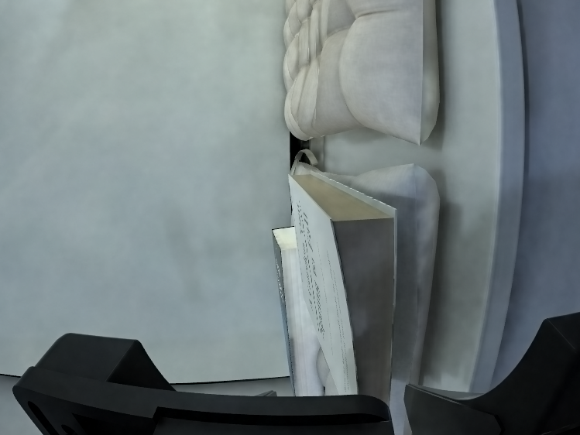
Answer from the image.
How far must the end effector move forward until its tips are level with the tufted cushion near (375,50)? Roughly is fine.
roughly 12 centimeters
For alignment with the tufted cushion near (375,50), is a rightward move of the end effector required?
yes
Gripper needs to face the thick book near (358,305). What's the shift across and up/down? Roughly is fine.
right: 1 centimeter, then up: 4 centimeters
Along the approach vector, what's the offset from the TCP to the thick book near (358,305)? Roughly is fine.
roughly 2 centimeters
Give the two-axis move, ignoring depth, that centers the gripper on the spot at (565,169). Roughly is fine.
right: 16 centimeters, then up: 9 centimeters
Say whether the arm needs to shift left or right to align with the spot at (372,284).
right
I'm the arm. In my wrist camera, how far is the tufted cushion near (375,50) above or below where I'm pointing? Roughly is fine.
up: 16 centimeters
